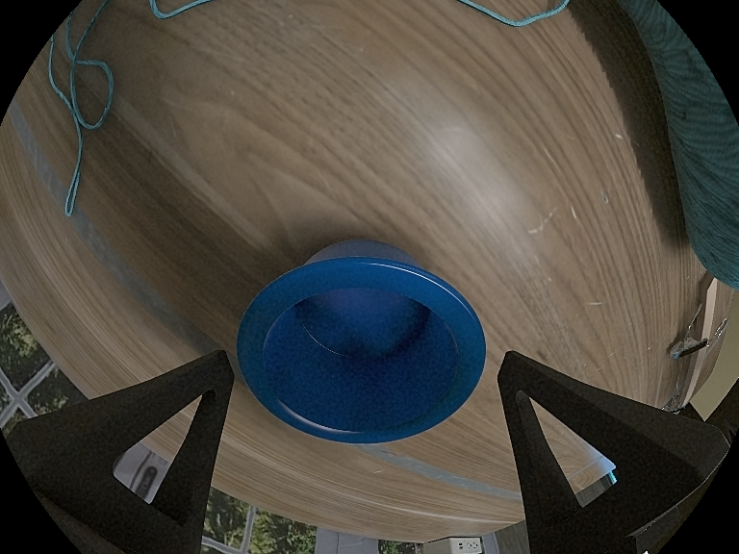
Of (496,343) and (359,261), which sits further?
(496,343)

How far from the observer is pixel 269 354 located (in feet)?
0.296

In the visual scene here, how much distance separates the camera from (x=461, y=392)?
0.286 feet

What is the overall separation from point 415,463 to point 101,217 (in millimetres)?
284

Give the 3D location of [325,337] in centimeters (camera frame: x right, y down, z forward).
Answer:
(-2.1, 2.9, 12.9)

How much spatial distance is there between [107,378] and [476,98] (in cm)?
34.1

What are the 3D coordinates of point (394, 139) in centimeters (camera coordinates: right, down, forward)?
(0.9, -5.1, 9.4)

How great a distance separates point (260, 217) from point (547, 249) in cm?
13.1

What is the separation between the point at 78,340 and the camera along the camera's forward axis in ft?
0.473

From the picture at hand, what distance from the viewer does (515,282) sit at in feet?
0.393

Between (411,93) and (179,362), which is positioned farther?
(179,362)

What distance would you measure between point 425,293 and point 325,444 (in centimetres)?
16.8

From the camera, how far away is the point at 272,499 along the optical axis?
9.71 inches

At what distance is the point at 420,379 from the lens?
4.29 inches

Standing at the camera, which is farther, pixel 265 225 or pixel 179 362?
pixel 179 362

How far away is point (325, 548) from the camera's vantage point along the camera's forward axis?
28.1 cm

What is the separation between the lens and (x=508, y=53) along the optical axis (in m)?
0.076

